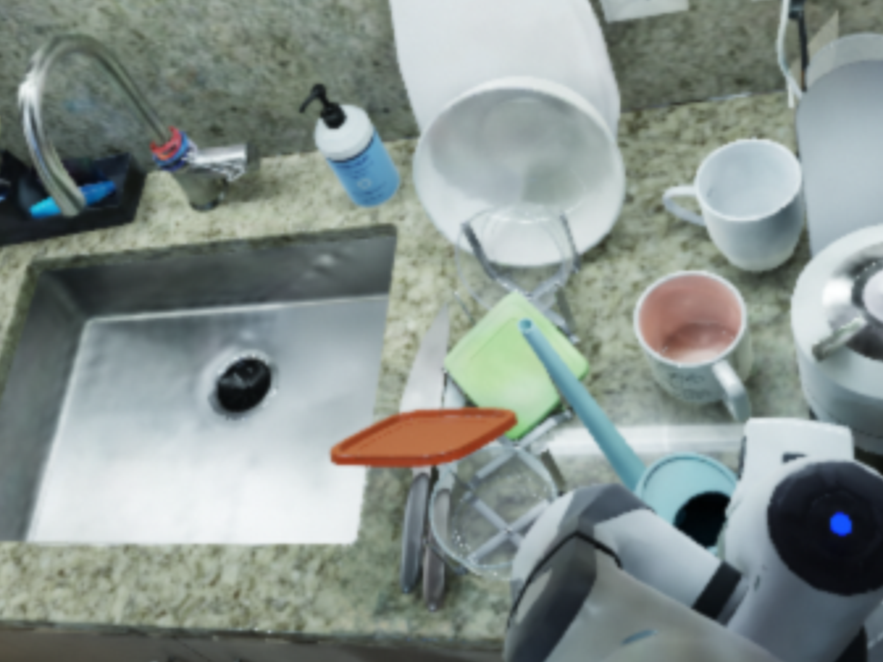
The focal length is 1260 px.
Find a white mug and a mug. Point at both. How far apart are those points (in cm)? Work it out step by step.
White mug: at (739, 200), depth ≈ 126.2 cm
Mug: at (702, 332), depth ≈ 122.6 cm
Difference in the image plane ≈ 14.0 cm
Depth difference = 126.2 − 122.6 = 3.6 cm
Straight-line distance = √(difference in the image plane² + depth difference²) = √(14.0² + 3.6²) = 14.5 cm
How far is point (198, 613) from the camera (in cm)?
128.7
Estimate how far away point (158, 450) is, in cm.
160.8
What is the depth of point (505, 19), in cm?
126.4
